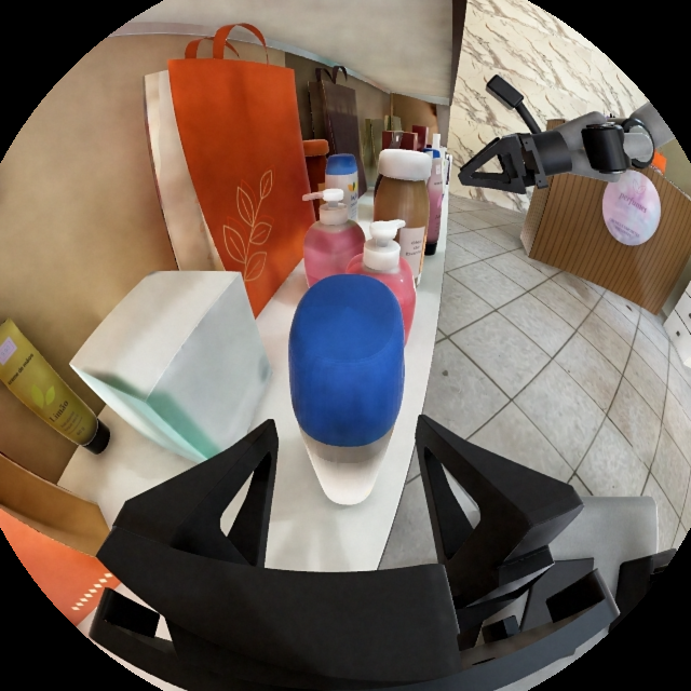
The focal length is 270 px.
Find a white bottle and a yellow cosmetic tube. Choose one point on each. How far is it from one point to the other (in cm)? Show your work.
White bottle: pixel (351, 385), depth ~ 6.2 cm
Yellow cosmetic tube: pixel (61, 408), depth ~ 12.2 cm
Gap across the image ~ 22.9 cm
Depth gap = 12.2 - 6.2 = 6.0 cm
Distance = sqrt(gap across the image**2 + depth gap**2) = sqrt(22.9**2 + 6.0**2) = 23.7 cm
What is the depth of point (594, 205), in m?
0.909
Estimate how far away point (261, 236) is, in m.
0.265
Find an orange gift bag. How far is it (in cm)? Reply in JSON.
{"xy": [247, 140], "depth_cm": 20.2}
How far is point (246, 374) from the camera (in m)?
0.181
